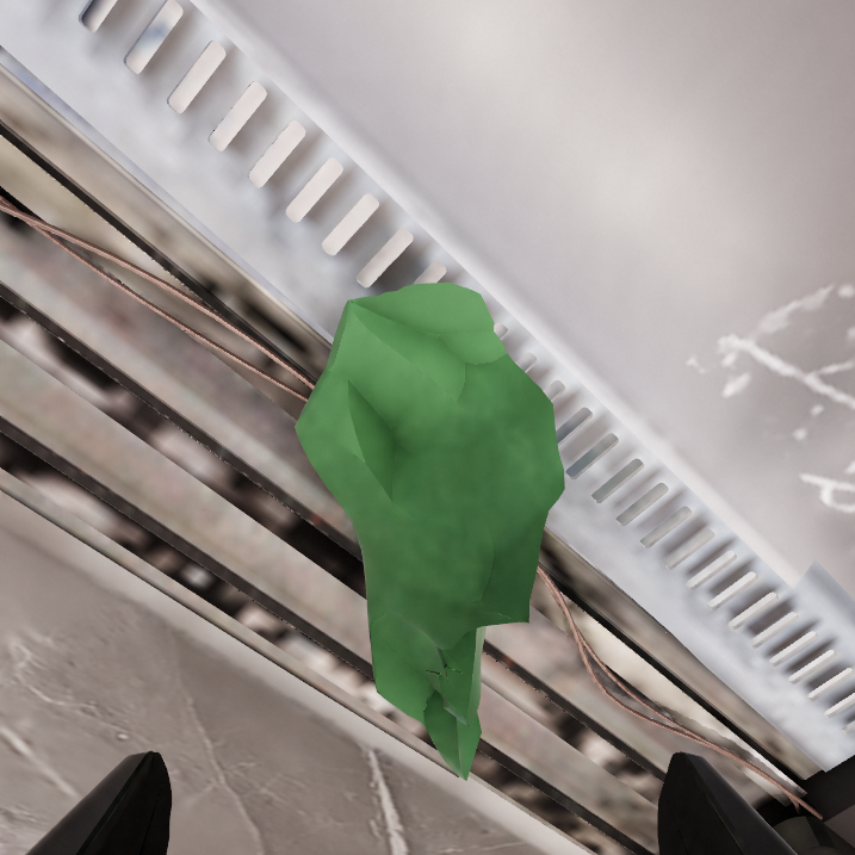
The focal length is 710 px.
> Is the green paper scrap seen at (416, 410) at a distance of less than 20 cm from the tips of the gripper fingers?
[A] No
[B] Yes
[B]
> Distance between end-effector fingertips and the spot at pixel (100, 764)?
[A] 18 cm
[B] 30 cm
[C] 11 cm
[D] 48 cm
[A]
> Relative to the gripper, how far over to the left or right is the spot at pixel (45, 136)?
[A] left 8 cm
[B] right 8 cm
[A]
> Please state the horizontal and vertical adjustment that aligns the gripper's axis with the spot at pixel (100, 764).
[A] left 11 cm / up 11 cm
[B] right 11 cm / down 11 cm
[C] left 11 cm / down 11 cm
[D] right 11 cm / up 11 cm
[C]
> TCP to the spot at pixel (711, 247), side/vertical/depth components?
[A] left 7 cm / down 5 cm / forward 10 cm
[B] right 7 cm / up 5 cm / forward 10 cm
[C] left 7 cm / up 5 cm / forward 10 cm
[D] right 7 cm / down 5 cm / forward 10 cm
[B]
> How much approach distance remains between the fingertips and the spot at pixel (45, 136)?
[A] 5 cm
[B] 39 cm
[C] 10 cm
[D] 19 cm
[C]
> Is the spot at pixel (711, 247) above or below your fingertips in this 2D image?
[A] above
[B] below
[A]
